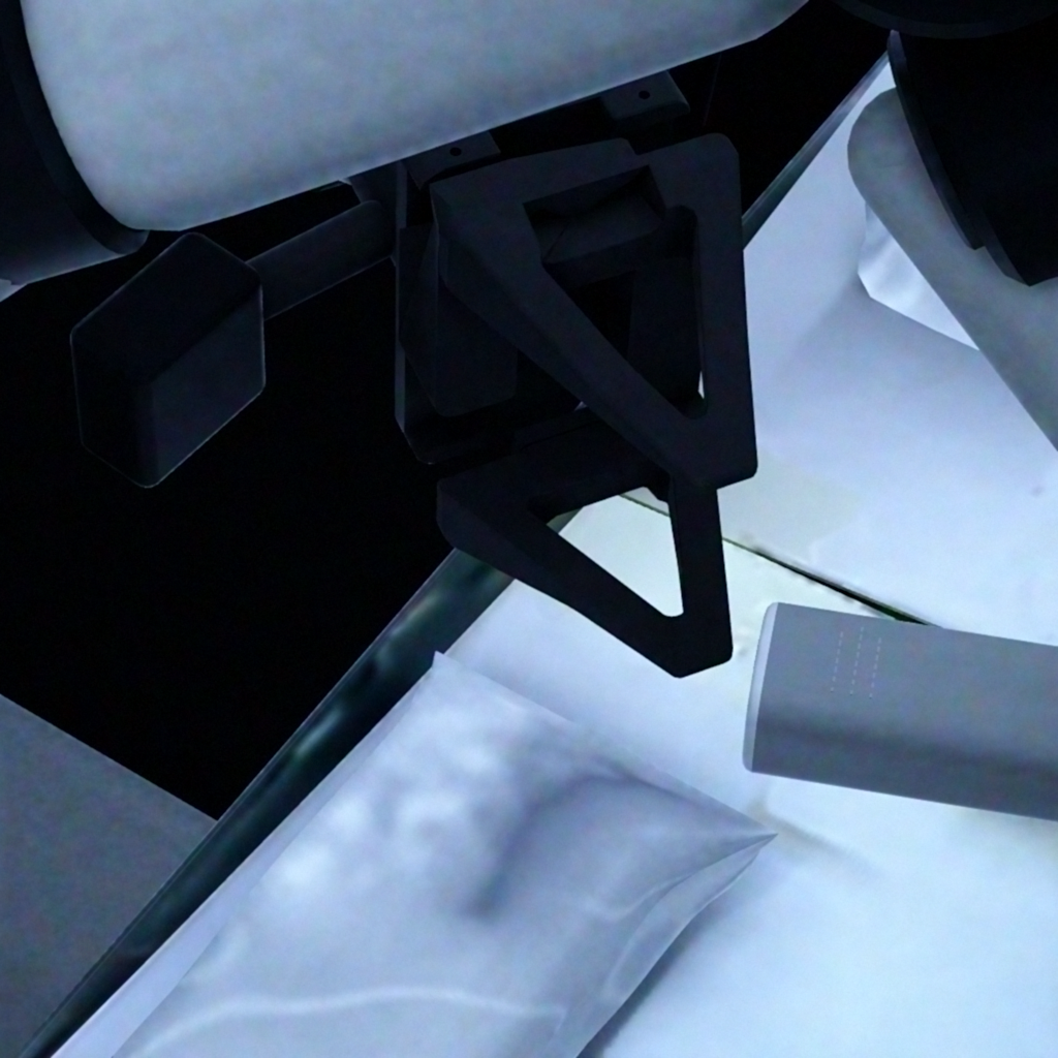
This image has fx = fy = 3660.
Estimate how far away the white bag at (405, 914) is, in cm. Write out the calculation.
Real span ≈ 9.3 cm
Edge pixels: (301, 830), (579, 1053)
Apparent span = sqrt((579 - 301)^2 + (1053 - 830)^2) = 356 px
Distance = focal length * real span / apparent span = 3660 * 9.3 / 356 = 95.6 cm
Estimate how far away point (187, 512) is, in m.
2.062
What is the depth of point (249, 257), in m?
2.180
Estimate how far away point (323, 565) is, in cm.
203.2
